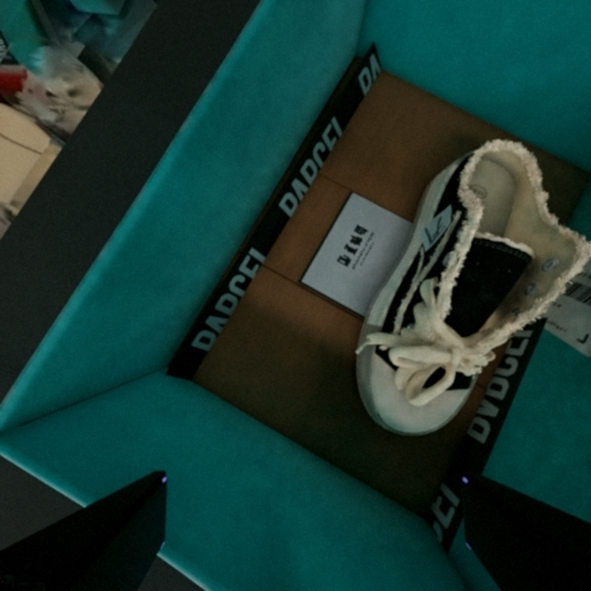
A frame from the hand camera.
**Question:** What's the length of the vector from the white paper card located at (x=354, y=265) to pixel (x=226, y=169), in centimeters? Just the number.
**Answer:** 14.9

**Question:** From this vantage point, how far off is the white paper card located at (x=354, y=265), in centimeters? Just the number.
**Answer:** 25.5

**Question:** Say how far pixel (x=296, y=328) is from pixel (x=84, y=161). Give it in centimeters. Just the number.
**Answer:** 29.4

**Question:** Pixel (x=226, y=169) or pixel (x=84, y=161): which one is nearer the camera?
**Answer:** pixel (x=226, y=169)

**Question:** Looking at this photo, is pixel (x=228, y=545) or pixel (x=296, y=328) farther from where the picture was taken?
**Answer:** pixel (x=296, y=328)

